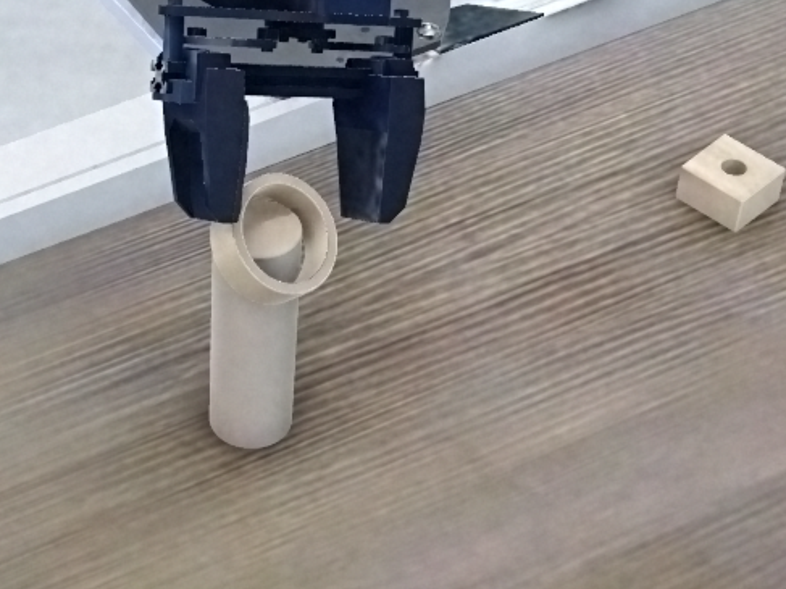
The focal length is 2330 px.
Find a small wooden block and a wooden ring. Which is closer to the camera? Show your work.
Small wooden block: at (744, 176), depth ≈ 90.7 cm
Wooden ring: at (239, 270), depth ≈ 75.2 cm
Comparison: 75.2 < 90.7
Closer to the camera: wooden ring
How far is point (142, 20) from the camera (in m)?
1.008
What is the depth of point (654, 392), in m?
0.846
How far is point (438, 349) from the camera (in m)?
0.861
